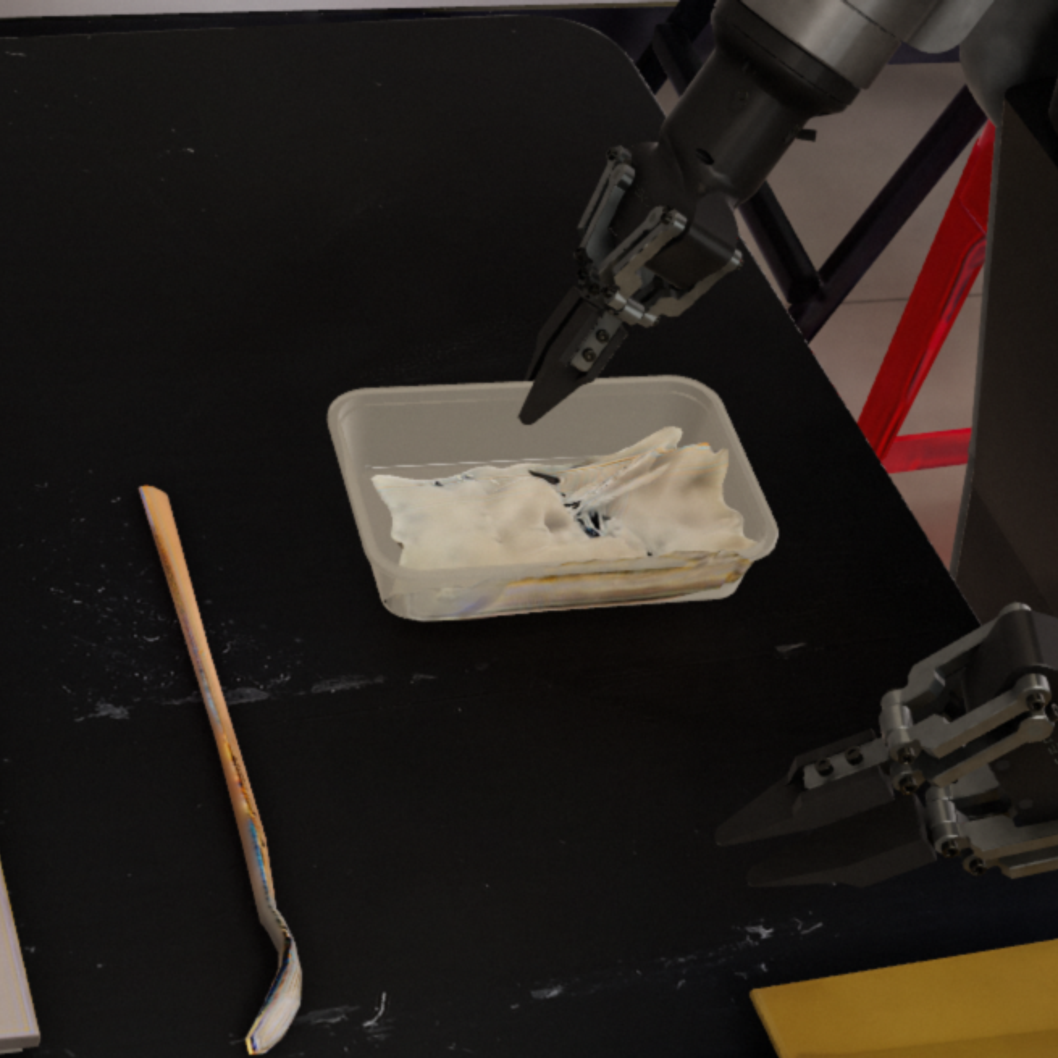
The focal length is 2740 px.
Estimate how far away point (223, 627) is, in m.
1.106
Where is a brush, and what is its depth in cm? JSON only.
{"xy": [257, 864], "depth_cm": 100.2}
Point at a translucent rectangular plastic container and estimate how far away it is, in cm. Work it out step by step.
Location: (695, 514)
Endpoints: (352, 507), (758, 486)
Apparent size = sqrt((758 - 352)^2 + (507 - 486)^2) = 407 px
Real size: about 17.5 cm
Distance = focal length * real size / apparent size = 2740 * 17.5 / 407 = 117.8 cm
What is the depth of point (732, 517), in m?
1.158
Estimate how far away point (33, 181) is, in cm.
130.7
